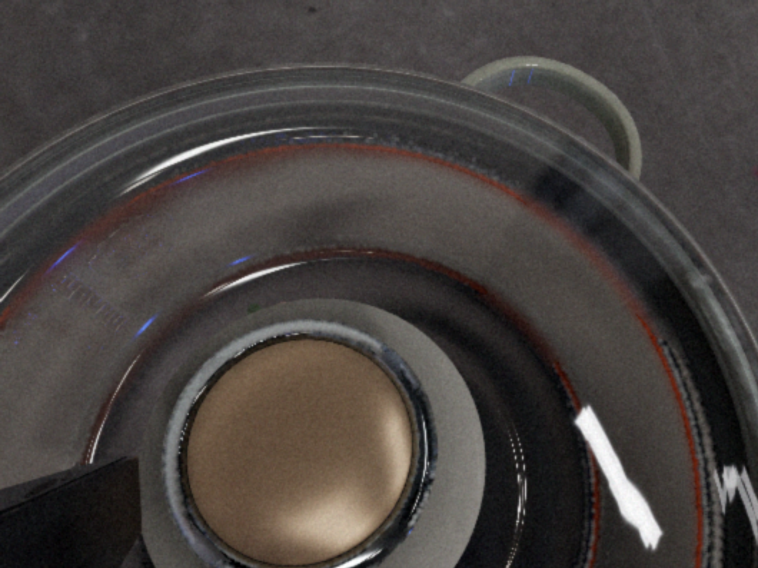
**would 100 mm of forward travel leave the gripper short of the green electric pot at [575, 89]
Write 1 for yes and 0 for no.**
1

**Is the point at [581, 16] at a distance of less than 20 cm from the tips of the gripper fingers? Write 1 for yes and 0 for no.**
0

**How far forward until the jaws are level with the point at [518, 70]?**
Roughly 16.2 cm ahead of the tips.

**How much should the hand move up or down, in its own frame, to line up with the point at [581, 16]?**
It's 13.4 cm up in the gripper's frame.

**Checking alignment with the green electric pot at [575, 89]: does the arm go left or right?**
Looks like right.

